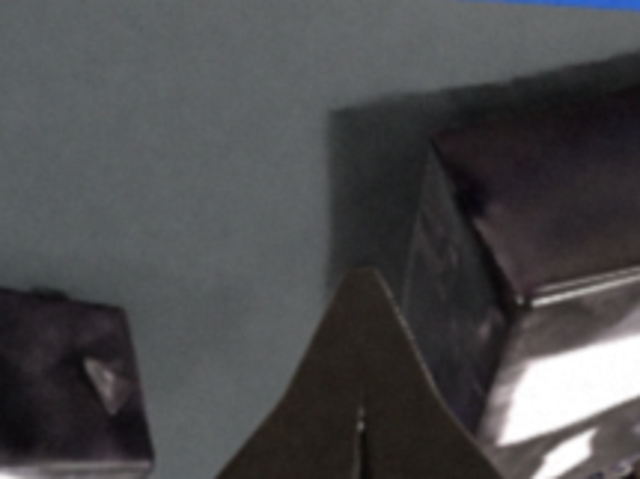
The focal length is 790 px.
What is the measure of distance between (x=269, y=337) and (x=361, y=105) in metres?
0.207

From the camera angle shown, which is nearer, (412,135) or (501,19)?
(501,19)

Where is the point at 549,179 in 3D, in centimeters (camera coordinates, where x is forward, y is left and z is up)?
(36.5, -10.9, 2.9)

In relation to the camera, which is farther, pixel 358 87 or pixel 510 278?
pixel 358 87

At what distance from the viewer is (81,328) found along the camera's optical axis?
1.329 ft

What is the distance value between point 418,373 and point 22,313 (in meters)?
0.336

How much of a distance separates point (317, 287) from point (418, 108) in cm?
15.2

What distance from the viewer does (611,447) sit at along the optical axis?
21.89 inches

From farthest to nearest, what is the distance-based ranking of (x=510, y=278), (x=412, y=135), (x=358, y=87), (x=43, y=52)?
(x=412, y=135)
(x=358, y=87)
(x=510, y=278)
(x=43, y=52)

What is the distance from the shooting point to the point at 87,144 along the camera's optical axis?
1.074 feet

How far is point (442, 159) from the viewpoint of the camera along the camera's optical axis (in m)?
0.375

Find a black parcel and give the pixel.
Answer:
(573, 340)

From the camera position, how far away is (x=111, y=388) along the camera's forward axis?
38.5 centimetres

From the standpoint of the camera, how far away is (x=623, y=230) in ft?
1.149

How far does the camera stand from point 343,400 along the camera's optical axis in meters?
0.078

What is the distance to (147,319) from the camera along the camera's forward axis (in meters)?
0.454

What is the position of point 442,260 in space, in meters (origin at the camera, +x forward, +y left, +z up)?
(0.421, -0.066, -0.009)

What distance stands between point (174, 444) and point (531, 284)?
0.361 m
